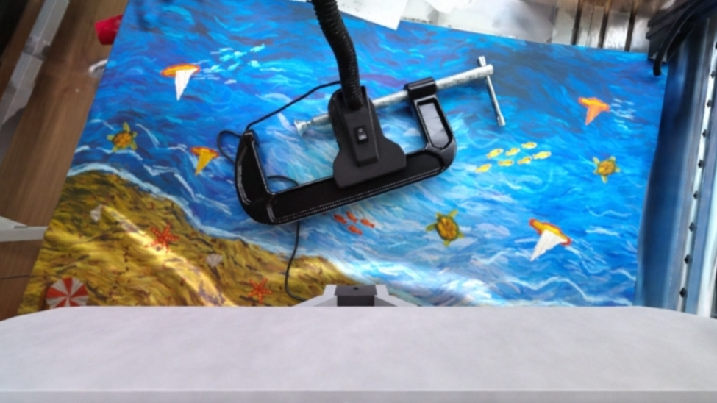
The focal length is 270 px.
The black lamp power cord at (259, 120) and the desk lamp at (355, 153) are 14.2 cm apart.
Checking the desk lamp at (355, 153) against the spot at (205, 180), the farther from the camera turns out to be the spot at (205, 180).
The distance between the lens and the black lamp power cord at (259, 120) is 35.7 cm.
The depth of the spot at (697, 23) is 36.1 cm.
Checking the spot at (685, 298) against the spot at (194, 329), the farther from the camera turns out to be the spot at (685, 298).
Between the spot at (697, 23) and the spot at (685, 298), the distance is 36.5 cm.
